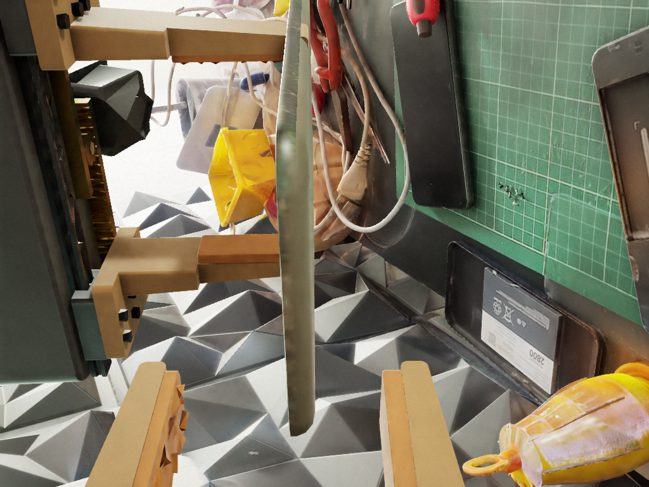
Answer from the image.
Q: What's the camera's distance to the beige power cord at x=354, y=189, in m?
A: 0.627 meters
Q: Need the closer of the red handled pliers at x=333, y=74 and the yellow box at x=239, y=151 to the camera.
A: the red handled pliers
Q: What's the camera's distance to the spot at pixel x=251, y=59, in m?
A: 0.184 meters
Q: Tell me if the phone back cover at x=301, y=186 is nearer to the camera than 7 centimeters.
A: no
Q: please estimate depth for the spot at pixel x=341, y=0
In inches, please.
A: 23.8 inches
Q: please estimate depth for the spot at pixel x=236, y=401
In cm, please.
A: 48.5 centimeters
